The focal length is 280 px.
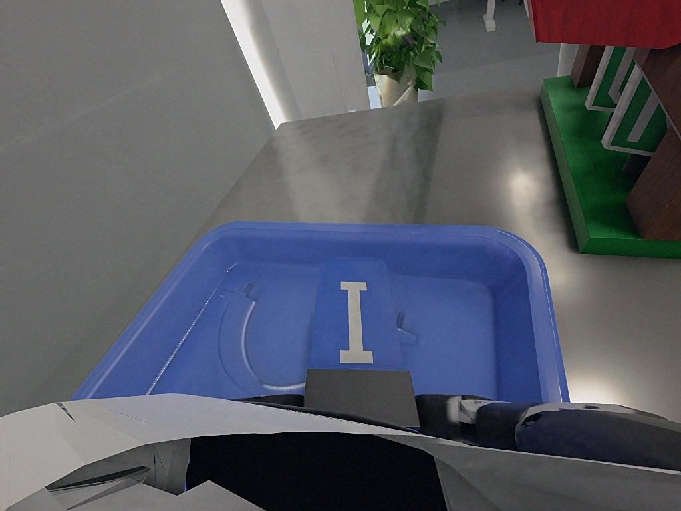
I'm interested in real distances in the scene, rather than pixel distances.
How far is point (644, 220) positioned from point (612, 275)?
3.5 cm

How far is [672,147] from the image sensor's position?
0.478 ft

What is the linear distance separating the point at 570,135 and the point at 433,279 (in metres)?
0.18

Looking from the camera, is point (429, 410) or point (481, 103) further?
point (481, 103)

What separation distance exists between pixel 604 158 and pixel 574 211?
56 millimetres

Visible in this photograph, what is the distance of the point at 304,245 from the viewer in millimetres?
227

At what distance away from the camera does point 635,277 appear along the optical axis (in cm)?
16.7

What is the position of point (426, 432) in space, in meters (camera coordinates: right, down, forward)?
(0.026, 0.054, 0.086)

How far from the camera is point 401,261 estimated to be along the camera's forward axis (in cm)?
20.2

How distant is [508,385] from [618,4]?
154 mm

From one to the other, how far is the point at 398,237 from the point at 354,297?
0.250ft

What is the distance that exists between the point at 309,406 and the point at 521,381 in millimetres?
101

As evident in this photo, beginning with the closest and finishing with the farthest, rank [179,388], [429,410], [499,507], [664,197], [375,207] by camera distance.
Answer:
[499,507]
[429,410]
[664,197]
[179,388]
[375,207]

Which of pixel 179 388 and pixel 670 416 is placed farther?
pixel 179 388

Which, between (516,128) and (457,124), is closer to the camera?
(516,128)

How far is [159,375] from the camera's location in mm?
201

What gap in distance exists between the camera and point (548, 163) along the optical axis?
24.8cm

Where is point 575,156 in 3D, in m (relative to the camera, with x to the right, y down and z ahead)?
(0.184, -0.077, 0.222)

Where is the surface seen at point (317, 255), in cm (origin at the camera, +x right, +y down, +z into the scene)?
(-1.8, 0.0, 22.7)

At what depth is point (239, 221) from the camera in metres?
0.25

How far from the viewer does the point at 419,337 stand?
0.569ft

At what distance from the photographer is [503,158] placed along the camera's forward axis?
0.27 metres

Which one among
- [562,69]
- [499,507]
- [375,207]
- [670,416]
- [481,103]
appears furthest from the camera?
[562,69]
